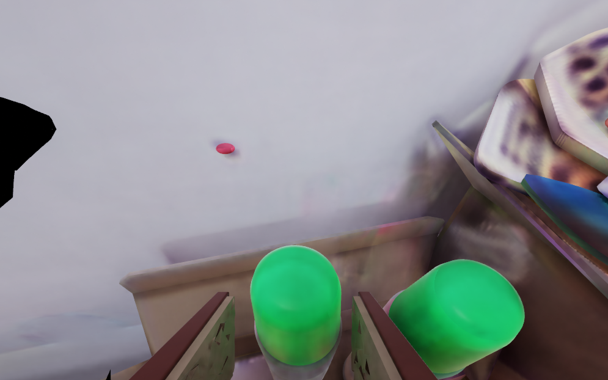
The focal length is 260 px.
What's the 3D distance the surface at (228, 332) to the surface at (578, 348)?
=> Estimated: 128 mm.
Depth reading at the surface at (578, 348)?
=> I'd say 95 mm.
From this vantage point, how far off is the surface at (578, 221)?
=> 73 mm or so.
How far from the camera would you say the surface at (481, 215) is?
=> Roughly 123 mm.
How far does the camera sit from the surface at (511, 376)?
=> The depth is 126 mm.
